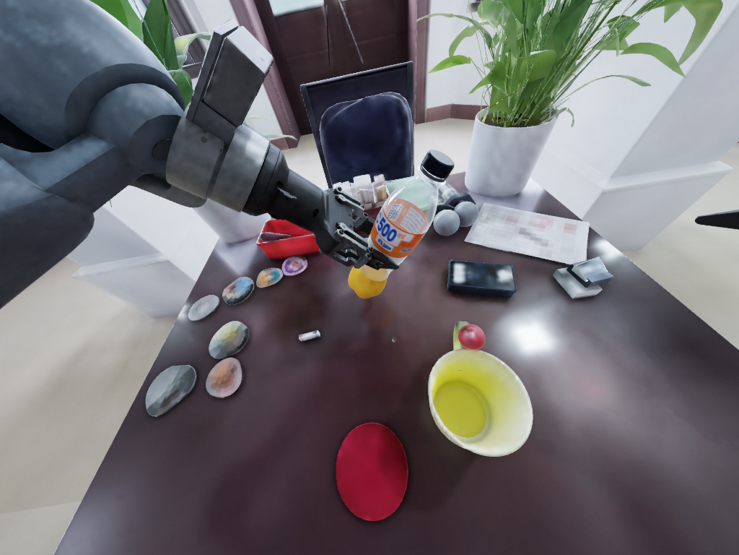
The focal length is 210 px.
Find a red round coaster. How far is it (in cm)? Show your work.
Position in the image: (372, 495)
Opposite edges: (335, 471), (407, 471)
Apparent size = 407 - 335 = 72 px
Real size ~ 8.7 cm
Depth = focal length * real size / apparent size = 210 * 8.7 / 72 = 25.4 cm
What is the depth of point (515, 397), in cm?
22.3
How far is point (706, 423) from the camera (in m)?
0.244
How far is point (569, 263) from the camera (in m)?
0.394
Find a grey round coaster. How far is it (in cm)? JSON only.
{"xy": [166, 387], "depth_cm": 36.2}
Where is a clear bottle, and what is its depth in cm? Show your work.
Position in the image: (391, 228)
Opposite edges: (381, 252), (433, 175)
Apparent size = sqrt((433 - 381)**2 + (252 - 175)**2) = 93 px
Real size ~ 10.6 cm
Depth = focal length * real size / apparent size = 210 * 10.6 / 93 = 23.9 cm
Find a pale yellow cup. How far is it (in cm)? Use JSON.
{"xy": [475, 409], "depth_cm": 28.0}
